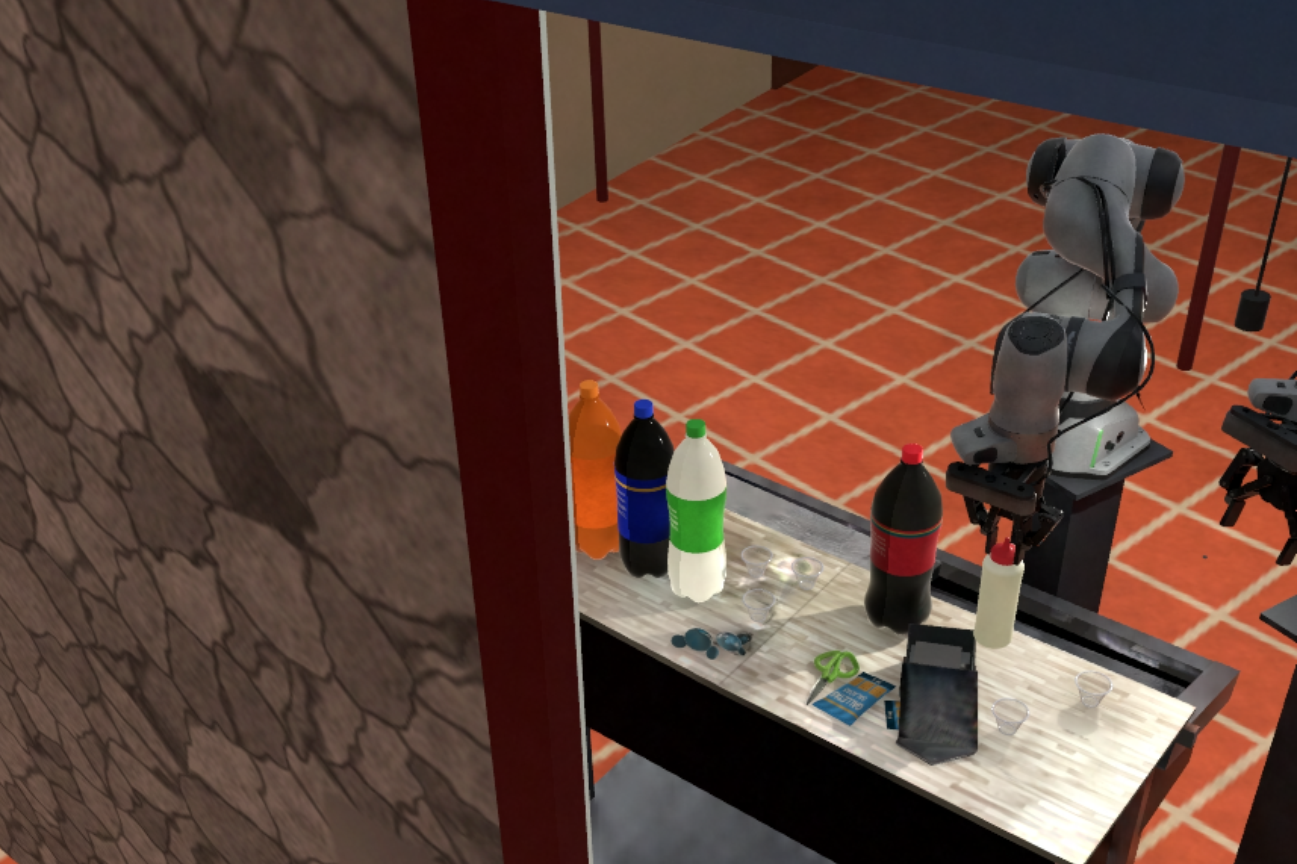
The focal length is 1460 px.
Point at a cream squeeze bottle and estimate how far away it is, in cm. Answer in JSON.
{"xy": [1005, 590], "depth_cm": 207.7}
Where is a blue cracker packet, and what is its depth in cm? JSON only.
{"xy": [860, 690], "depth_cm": 222.9}
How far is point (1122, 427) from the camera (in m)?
2.613
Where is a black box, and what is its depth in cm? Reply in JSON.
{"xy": [925, 724], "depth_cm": 214.9}
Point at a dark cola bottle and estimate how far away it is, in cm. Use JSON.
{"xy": [910, 563], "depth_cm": 223.1}
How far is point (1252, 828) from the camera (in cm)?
254.7
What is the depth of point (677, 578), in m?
2.408
